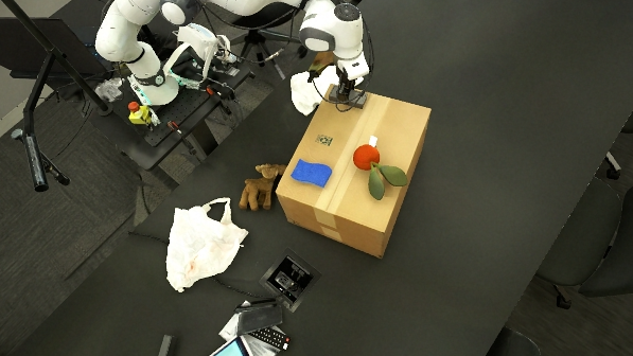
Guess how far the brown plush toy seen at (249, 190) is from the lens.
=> 1.50 metres
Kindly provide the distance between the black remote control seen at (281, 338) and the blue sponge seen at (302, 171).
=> 0.54 metres
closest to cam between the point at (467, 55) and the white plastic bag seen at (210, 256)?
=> the white plastic bag seen at (210, 256)
